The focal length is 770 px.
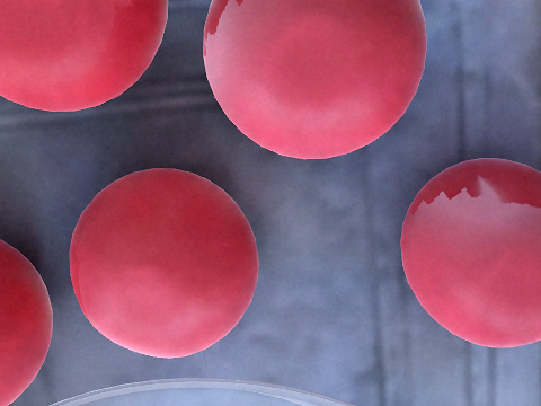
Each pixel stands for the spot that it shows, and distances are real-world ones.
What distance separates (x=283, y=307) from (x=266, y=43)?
114 millimetres

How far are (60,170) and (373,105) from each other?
115 millimetres

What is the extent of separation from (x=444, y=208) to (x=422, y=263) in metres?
0.02

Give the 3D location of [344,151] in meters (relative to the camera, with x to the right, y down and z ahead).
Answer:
(0.020, -0.014, 0.207)

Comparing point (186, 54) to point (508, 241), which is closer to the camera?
point (508, 241)

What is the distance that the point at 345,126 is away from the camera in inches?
7.66

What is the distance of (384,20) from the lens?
0.610 feet

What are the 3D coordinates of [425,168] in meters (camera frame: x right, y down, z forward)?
(0.051, -0.011, 0.251)

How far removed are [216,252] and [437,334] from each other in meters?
0.10

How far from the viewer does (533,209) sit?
0.689ft

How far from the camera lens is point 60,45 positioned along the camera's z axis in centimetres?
18.3

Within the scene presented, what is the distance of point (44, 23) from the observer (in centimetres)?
18.1

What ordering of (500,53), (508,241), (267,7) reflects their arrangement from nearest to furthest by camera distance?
(267,7) < (508,241) < (500,53)

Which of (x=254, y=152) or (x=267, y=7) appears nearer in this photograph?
(x=267, y=7)

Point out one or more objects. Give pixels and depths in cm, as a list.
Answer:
- red tomato (485, 241): 20.8 cm

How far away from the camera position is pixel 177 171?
0.755 ft

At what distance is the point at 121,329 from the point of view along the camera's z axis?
8.59 inches

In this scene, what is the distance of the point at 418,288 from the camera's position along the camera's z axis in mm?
227
